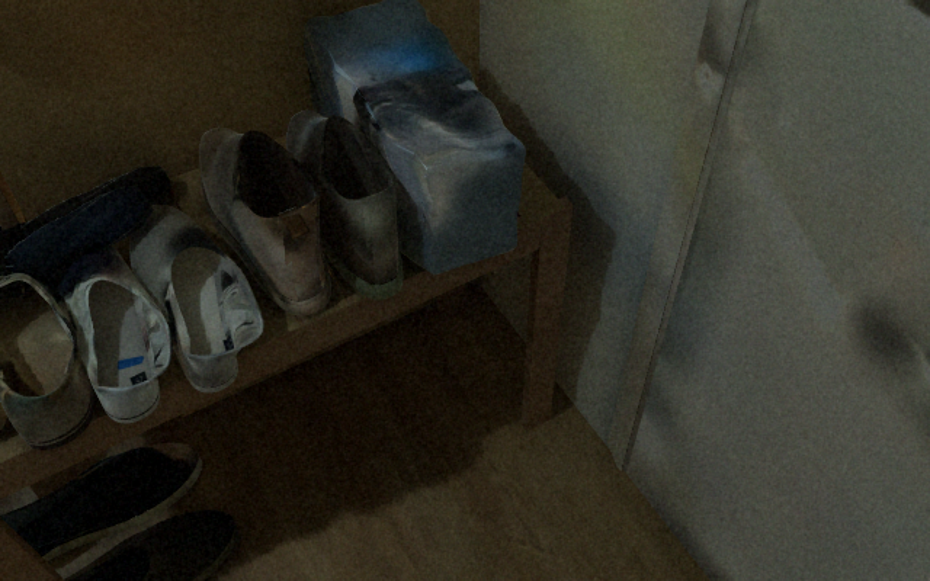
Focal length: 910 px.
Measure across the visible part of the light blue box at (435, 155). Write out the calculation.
Actual span ≈ 30.1 cm
Endpoints: (347, 11), (496, 255)
Apparent span = √((496 − 347)² + (255 − 11)²) = 286 px
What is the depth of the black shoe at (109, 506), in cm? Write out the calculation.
Actual span ≈ 9.9 cm
Endpoints: (90, 466), (122, 531)
Apparent span = √((122 − 90)² + (531 − 466)²) = 72 px
Distance from the camera = focal length × actual span / apparent span = 910 × 9.9 / 72 = 125.1 cm
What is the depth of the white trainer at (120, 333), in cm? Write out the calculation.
Actual span ≈ 7.9 cm
Endpoints: (79, 352), (162, 314)
Apparent span = √((162 − 79)² + (352 − 314)²) = 91 px
Distance from the camera = focal length × actual span / apparent span = 910 × 7.9 / 91 = 79.0 cm
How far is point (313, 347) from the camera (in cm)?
92.1
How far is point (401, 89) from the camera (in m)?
0.88
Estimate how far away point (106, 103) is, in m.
0.94
